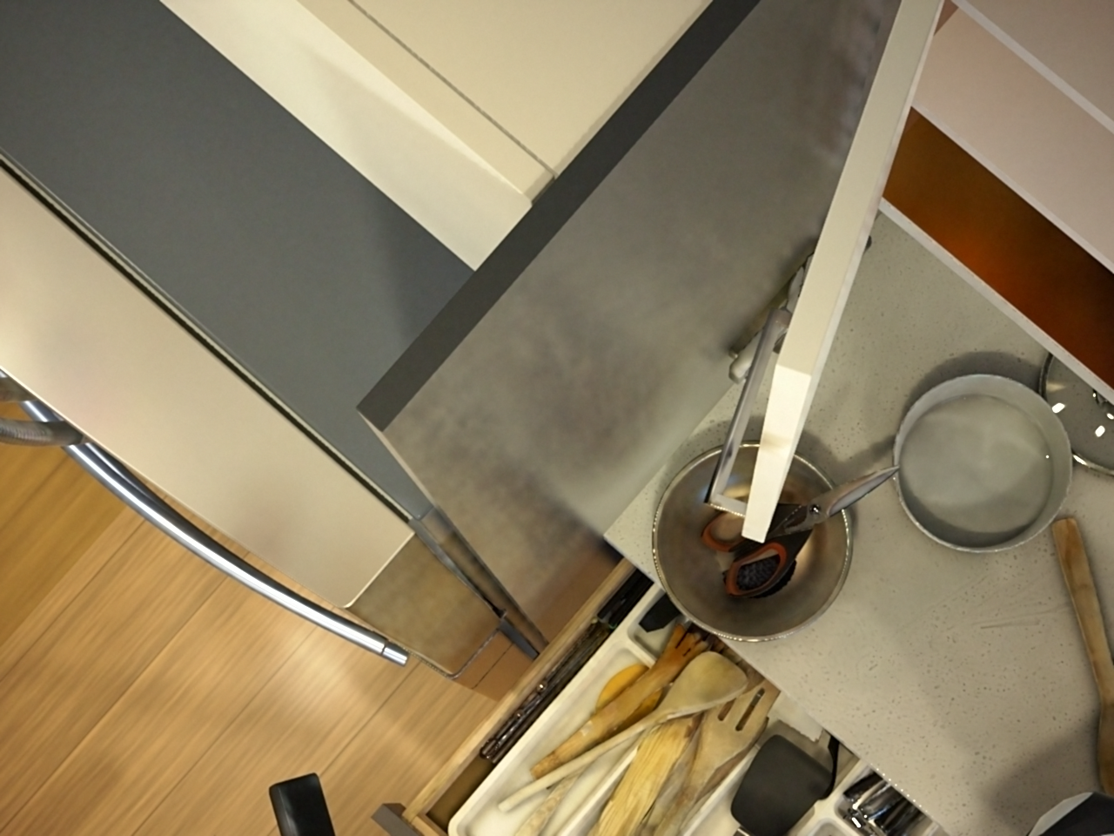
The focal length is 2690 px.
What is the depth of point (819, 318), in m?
1.371
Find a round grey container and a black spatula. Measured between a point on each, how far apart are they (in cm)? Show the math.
Round grey container: at (973, 494), depth ≈ 270.6 cm
Black spatula: at (788, 785), depth ≈ 278.8 cm
Gap in the image plane ≈ 35.2 cm
Depth gap = 278.8 - 270.6 = 8.2 cm
Total distance = sqrt(gap in the image plane^2 + depth gap^2) = sqrt(35.2^2 + 8.2^2) = 36.1 cm
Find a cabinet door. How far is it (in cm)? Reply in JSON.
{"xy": [900, 56], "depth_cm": 138.8}
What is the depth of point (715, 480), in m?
2.182
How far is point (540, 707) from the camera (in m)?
2.845
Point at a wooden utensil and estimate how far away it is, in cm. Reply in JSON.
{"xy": [1083, 580], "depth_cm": 268.6}
